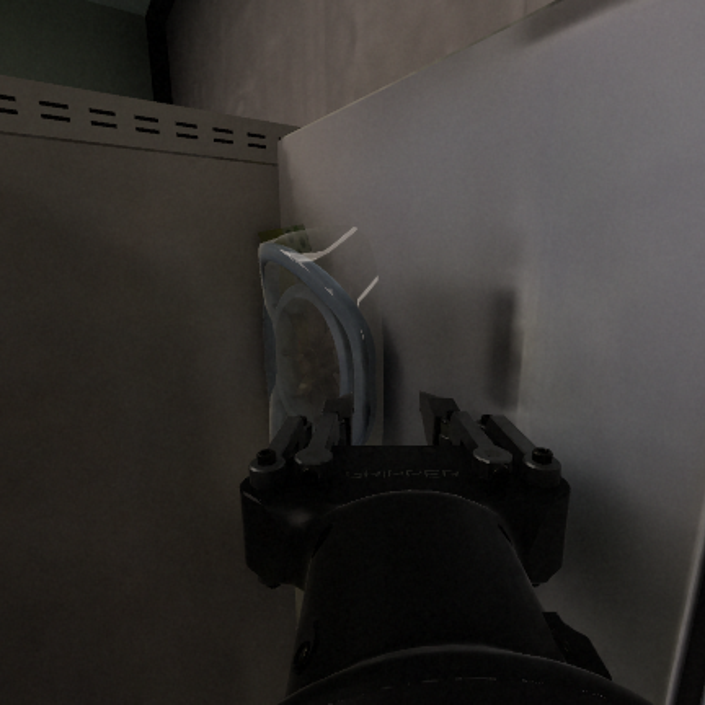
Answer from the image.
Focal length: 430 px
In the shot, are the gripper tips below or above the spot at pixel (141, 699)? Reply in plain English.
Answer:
In the shot, the gripper tips are above the spot at pixel (141, 699).
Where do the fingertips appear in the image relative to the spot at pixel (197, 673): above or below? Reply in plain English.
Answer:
In the image, the fingertips are above the spot at pixel (197, 673).
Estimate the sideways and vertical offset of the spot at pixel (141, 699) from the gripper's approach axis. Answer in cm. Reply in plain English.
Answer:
The in-plane displacement from the gripper axis to the spot at pixel (141, 699) amounts to 20 centimetres to the left and 29 centimetres down.
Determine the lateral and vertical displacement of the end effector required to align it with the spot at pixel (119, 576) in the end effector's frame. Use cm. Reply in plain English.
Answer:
The alignment correction needed for the spot at pixel (119, 576) in the gripper frame is 20 centimetres to the left and 17 centimetres down.
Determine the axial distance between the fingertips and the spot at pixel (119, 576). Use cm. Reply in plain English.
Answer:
Measured along the approach axis, the fingertips are short of the spot at pixel (119, 576) by 6 centimetres.
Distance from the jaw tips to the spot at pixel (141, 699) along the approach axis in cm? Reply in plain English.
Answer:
Along where the gripper points, the separation between its tips and the spot at pixel (141, 699) is 6 centimetres.
